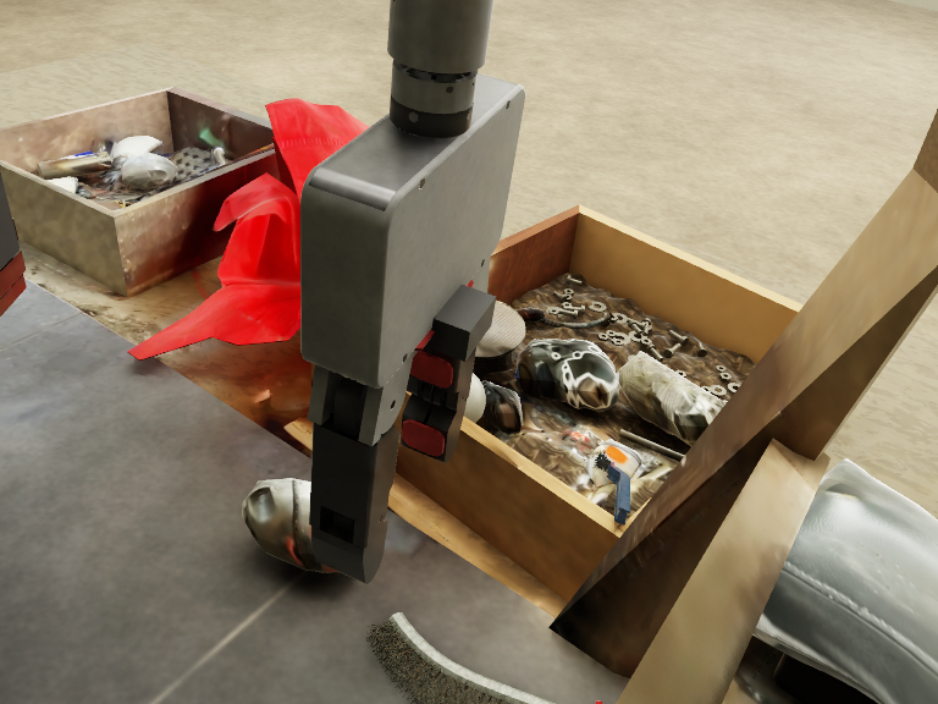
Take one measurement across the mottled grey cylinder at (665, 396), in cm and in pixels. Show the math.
Actual size ≈ 5.5 cm
Opposite edges: (650, 422), (679, 375)
Size in pixels = √((679 − 650)² + (422 − 375)²) = 55 px
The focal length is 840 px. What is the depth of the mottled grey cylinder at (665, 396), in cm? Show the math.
Depth = focal length × actual size ÷ size in pixels = 840 × 5.5 ÷ 55 = 84.0 cm
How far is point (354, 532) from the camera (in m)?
0.516
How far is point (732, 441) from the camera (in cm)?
45.6
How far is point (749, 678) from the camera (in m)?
0.641
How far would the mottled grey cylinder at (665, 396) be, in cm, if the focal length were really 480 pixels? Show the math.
Depth = focal length × actual size ÷ size in pixels = 480 × 5.5 ÷ 55 = 48.0 cm
